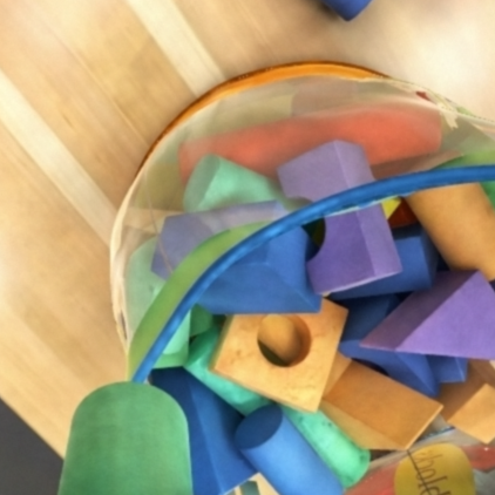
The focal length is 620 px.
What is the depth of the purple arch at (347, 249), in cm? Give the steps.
True size ≈ 5.0 cm
Edge pixels: (306, 262), (391, 236)
Size in pixels = √((391 − 306)² + (262 − 236)²) = 89 px
Depth = focal length × true size / size in pixels = 620 × 5.0 / 89 = 34.8 cm
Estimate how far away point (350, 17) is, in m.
0.432
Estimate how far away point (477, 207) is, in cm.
35.6
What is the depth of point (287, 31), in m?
0.462
